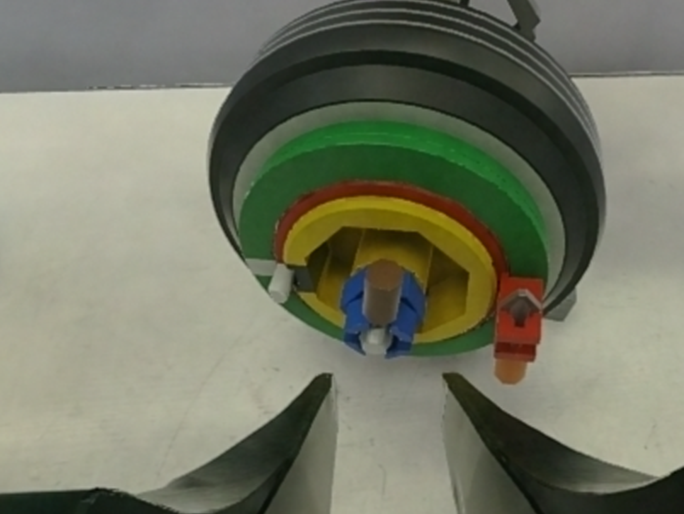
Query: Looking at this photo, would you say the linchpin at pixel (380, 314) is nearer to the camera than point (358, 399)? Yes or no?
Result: yes
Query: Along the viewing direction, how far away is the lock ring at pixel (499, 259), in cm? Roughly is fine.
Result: 17 cm
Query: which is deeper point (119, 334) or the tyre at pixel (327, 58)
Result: point (119, 334)
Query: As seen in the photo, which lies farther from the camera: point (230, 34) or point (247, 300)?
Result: point (230, 34)
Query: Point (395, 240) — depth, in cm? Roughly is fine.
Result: 19 cm
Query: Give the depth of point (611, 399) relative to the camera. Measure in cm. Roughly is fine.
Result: 29 cm
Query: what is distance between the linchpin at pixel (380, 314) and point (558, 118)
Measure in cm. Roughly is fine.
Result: 8 cm
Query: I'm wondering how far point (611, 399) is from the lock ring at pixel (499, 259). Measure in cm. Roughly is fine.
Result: 20 cm
